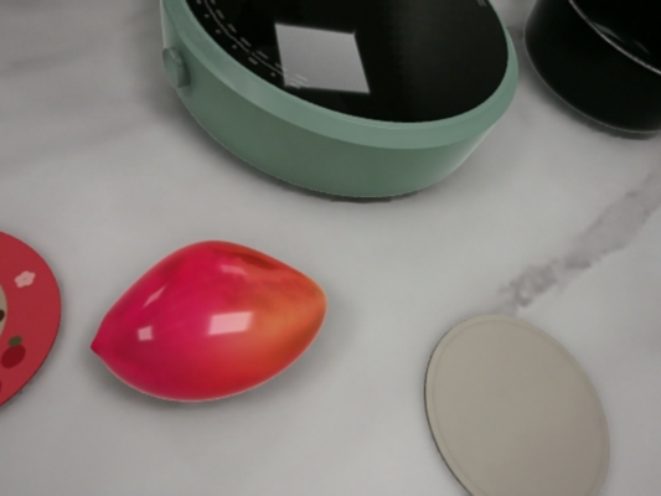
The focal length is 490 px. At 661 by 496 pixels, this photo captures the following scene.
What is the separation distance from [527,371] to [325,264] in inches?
5.74

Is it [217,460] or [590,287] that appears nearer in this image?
[217,460]

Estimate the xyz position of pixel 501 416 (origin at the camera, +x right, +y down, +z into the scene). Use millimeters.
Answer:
(102, 100, 294)

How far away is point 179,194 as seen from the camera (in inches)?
12.42

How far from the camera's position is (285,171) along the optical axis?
12.71 inches

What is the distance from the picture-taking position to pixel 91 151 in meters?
0.314

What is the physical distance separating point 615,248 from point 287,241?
270 millimetres

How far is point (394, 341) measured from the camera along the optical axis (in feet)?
0.994

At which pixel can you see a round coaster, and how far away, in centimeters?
(533, 423), 29.7 centimeters

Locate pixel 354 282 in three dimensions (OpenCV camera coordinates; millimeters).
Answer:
(15, 22, 317)

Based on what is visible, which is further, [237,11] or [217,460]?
[237,11]

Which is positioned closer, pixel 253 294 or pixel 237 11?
pixel 253 294

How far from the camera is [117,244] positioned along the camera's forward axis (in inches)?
11.31

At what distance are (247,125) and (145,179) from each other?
2.95 inches

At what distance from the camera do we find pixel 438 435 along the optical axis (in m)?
0.277

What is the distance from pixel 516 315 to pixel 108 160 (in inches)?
11.37

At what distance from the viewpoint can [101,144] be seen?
31.9 centimetres

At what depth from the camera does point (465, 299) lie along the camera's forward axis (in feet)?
1.092
